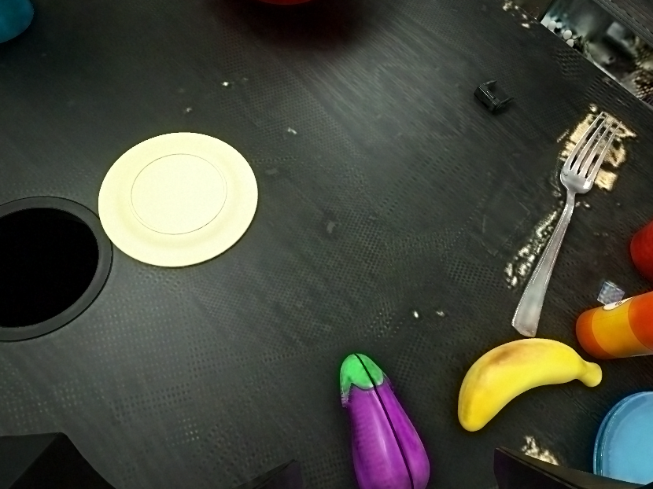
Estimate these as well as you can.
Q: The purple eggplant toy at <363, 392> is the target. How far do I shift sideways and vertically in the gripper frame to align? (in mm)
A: left by 12 and down by 28
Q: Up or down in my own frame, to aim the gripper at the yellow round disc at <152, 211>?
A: up
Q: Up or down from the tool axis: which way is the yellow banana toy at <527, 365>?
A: down
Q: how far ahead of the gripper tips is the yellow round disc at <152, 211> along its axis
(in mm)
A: 137
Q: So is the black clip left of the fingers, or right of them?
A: right
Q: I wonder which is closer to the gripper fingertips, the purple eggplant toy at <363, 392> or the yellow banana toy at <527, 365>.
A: purple eggplant toy
